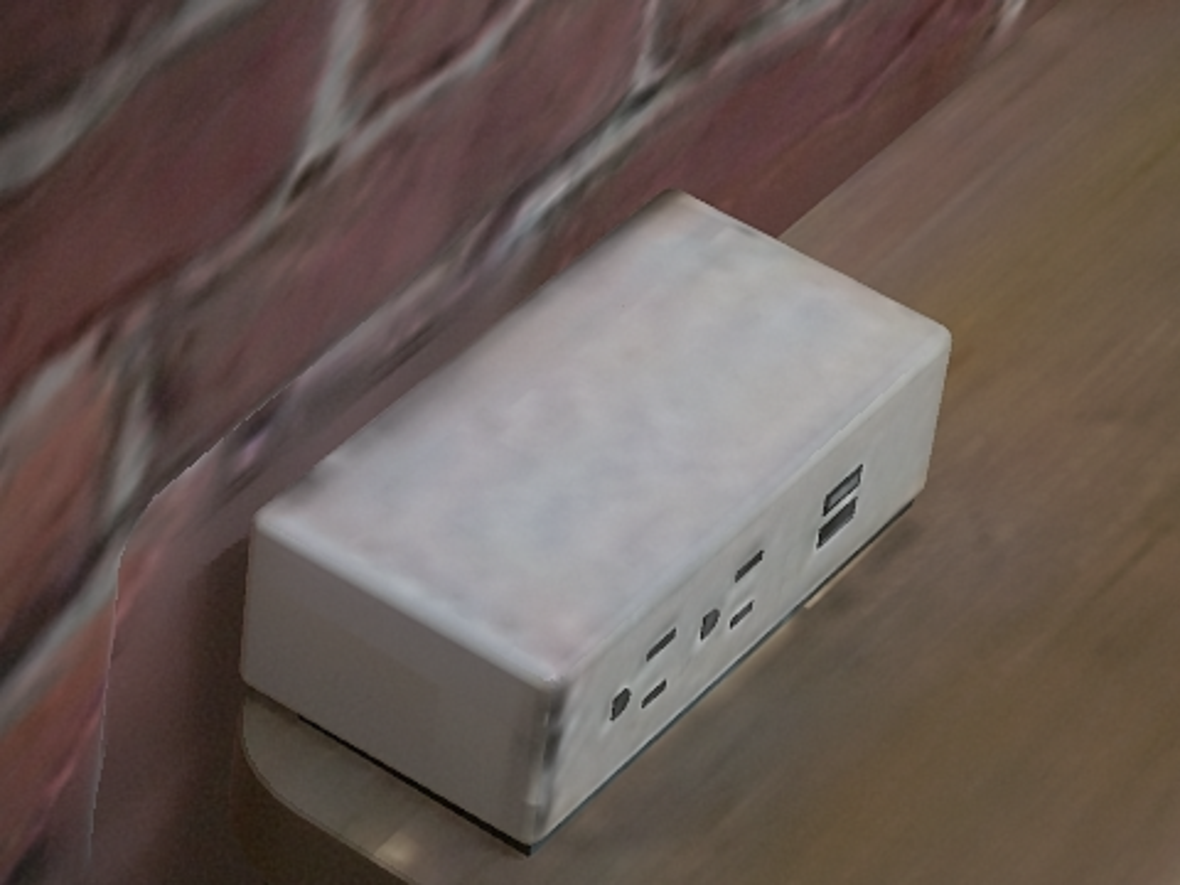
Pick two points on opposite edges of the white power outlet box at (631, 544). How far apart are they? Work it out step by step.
Physical size ≈ 8.2 cm
Endpoints: (456, 354), (741, 663)
Apparent size = sqrt((741 - 456)^2 + (663 - 354)^2) = 420 px
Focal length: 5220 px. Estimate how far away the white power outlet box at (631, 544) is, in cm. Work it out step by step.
Depth = focal length * physical size / apparent size = 5220 * 8.2 / 420 = 101.9 cm
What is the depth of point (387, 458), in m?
0.991
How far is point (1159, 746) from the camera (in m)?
1.030
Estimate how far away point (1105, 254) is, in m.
1.146
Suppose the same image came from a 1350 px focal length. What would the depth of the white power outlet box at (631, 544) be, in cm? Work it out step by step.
Depth = focal length * physical size / apparent size = 1350 * 8.2 / 420 = 26.4 cm
